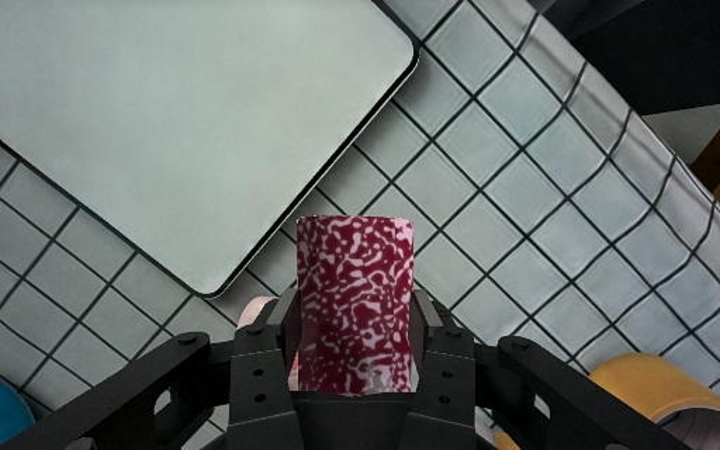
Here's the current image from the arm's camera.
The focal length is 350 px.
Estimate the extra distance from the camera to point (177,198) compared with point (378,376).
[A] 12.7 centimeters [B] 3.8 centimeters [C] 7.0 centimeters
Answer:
[C]
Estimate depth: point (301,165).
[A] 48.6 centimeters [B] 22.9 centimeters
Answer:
[B]
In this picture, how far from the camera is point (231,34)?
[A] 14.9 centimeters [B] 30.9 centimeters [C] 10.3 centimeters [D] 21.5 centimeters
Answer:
[D]
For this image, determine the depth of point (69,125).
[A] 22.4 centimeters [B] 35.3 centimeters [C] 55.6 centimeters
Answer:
[A]
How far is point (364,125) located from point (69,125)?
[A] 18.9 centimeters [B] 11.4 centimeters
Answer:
[A]
